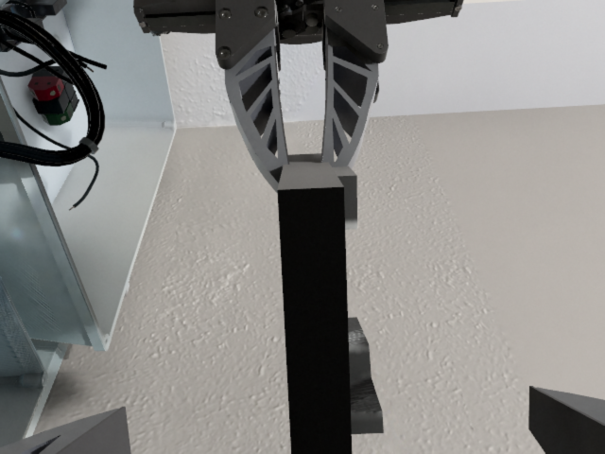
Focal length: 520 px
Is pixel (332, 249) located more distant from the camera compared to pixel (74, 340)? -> no
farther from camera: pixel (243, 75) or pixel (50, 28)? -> pixel (50, 28)
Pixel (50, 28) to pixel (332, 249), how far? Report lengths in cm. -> 54.3
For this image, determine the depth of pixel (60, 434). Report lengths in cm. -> 9.9
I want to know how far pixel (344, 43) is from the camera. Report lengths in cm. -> 22.4
